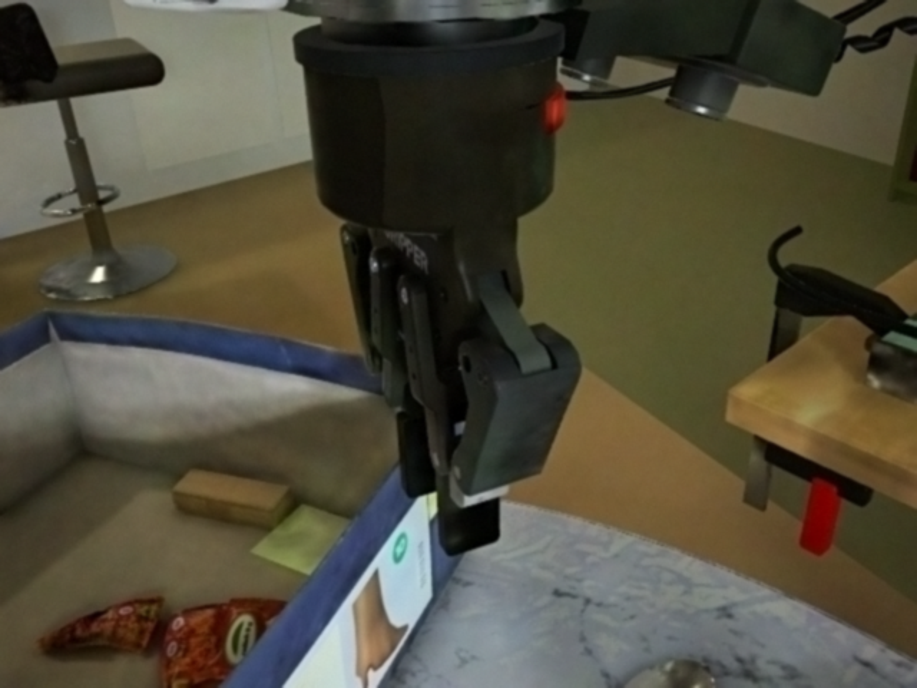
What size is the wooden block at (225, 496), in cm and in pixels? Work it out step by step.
Real span: about 7.9 cm
Endpoints: (173, 487), (290, 509)
Span in the image = sqrt((290 - 173)^2 + (509 - 487)^2) = 119 px
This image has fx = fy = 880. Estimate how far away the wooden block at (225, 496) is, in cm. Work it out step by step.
Distance = focal length * real span / span in the image = 880 * 7.9 / 119 = 58.4 cm
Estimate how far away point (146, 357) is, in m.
0.588
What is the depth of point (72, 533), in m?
0.566
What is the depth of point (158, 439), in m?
0.613
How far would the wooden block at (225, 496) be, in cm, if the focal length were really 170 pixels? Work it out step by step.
Distance = focal length * real span / span in the image = 170 * 7.9 / 119 = 11.3 cm
